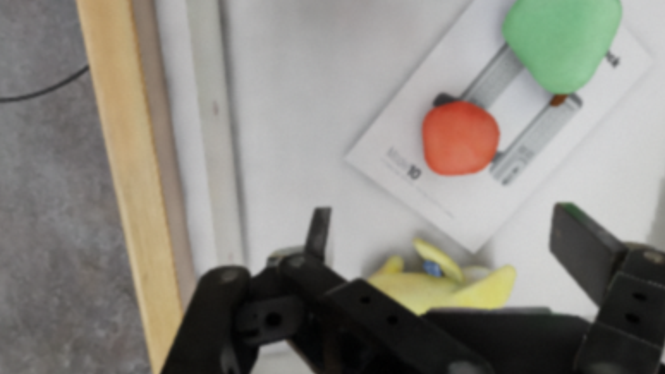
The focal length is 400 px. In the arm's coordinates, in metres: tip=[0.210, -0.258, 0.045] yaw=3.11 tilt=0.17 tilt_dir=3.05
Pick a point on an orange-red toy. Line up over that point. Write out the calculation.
Orange-red toy: at (449, 144)
Spot straight below the gripper: (370, 131)
Error right in the image ≈ 0.044 m
Error up in the image ≈ -0.001 m
Image right, in the arm's axes = (cos(yaw), sin(yaw)) = (cos(3.11), sin(3.11)) = (-1.000, 0.032)
Image up, in the arm's axes = (-sin(yaw), cos(yaw)) = (-0.032, -1.000)
Move = error right * image right + error up * image up = 0.044 * (-1.000, 0.032) + (-0.001) * (-0.032, -1.000) = (-0.044, 0.002) m
New position = tip + move = (0.210, -0.258) + (-0.044, 0.002) = (0.166, -0.256) m
Distance to move = sqrt((-0.044)^2 + 0.002^2) = 0.044 m
Already lined up (within 0.02 m)? 0.044 >= 0.02, so no
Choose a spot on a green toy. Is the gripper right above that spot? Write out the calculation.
Green toy: at (567, 0)
Spot straight below the gripper: (370, 131)
Error right in the image ≈ 0.108 m
Error up in the image ≈ 0.087 m
Image right, in the arm's axes = (cos(yaw), sin(yaw)) = (cos(3.11), sin(3.11)) = (-1.000, 0.032)
Image up, in the arm's axes = (-sin(yaw), cos(yaw)) = (-0.032, -1.000)
Move = error right * image right + error up * image up = 0.108 * (-1.000, 0.032) + 0.087 * (-0.032, -1.000) = (-0.111, -0.084) m
New position = tip + move = (0.210, -0.258) + (-0.111, -0.084) = (0.099, -0.342) m
Distance to move = sqrt((-0.111)^2 + (-0.084)^2) = 0.139 m
Lined up (within 0.02 m)? 0.139 >= 0.02, so no
